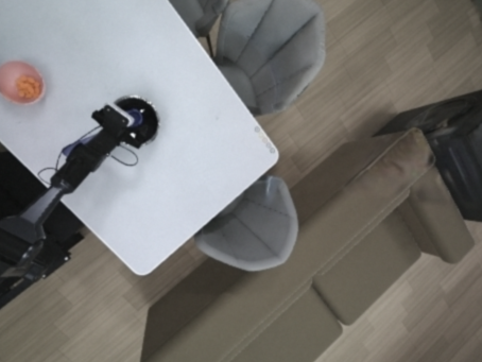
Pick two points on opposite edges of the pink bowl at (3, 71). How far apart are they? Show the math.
Actual span ≈ 12.9 cm
Edges: (20, 60), (20, 103)
Apparent span = 103 - 60 = 43 px
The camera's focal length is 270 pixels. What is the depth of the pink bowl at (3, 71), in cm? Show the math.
Distance from the camera = focal length × actual span / apparent span = 270 × 12.9 / 43 = 81.0 cm
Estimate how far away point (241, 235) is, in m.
1.197
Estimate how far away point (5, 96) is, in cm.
83.7
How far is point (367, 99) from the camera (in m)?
2.074
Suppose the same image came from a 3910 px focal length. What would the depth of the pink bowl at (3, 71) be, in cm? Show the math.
Distance from the camera = focal length × actual span / apparent span = 3910 × 12.9 / 43 = 1173.0 cm
